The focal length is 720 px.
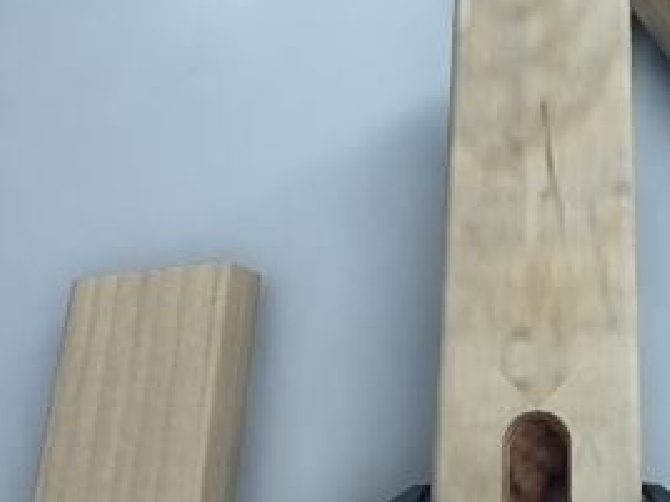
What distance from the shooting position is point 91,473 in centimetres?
16.6

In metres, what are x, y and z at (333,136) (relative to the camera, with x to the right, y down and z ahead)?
(0.003, -0.029, 0.201)

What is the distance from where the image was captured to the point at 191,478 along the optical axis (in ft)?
0.522

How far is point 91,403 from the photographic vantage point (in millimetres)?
171

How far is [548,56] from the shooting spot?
0.137m

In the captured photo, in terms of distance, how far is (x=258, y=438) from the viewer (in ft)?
0.585

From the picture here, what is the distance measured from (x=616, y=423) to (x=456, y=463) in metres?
0.027

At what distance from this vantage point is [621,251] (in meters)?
0.119

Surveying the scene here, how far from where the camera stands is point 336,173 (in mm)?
197

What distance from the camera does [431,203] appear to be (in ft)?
0.614

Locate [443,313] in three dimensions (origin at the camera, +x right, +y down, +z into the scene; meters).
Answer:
(0.019, 0.011, 0.125)
